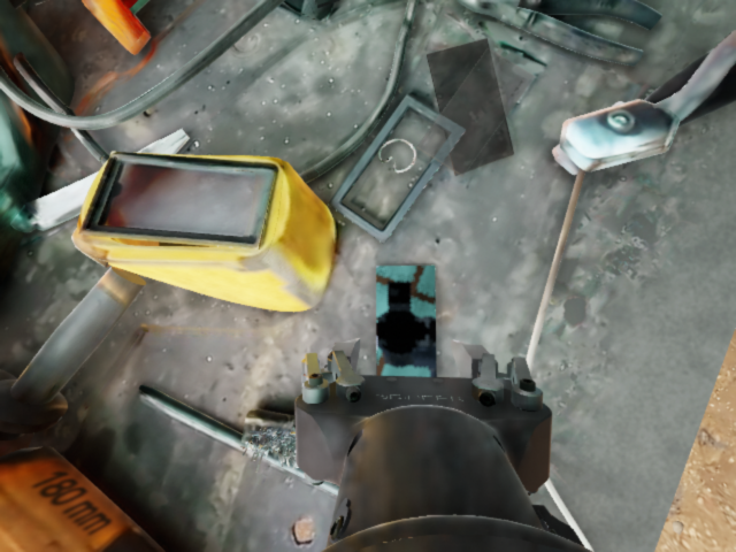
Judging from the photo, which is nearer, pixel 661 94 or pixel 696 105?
pixel 696 105

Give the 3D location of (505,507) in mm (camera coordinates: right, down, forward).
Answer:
(25, 41, 56)

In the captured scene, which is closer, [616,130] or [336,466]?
[336,466]

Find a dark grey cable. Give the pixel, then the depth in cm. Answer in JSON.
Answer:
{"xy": [143, 106], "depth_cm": 25.5}

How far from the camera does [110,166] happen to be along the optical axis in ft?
0.71

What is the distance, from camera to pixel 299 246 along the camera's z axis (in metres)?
0.23

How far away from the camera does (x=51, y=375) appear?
241 mm

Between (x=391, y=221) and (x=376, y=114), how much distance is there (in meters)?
0.10

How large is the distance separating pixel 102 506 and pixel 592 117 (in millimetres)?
493

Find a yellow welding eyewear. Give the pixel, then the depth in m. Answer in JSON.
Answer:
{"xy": [261, 237], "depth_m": 0.201}

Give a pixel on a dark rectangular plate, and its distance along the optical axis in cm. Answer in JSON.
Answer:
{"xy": [468, 54], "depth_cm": 27.9}

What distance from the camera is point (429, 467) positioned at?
6.3 cm

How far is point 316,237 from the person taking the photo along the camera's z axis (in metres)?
0.25

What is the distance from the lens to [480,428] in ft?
0.28

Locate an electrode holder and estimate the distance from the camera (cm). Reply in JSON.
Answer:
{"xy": [700, 78], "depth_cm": 20.9}

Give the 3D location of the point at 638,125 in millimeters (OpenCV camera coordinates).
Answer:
(192, -107, 222)

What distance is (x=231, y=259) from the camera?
7.84 inches

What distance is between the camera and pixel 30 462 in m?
0.24

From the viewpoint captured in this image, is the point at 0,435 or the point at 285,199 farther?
the point at 0,435

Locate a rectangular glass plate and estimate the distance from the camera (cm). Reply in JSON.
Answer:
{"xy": [399, 319], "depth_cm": 27.2}

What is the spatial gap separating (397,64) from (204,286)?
9.89 inches

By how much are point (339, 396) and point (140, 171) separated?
21.4cm
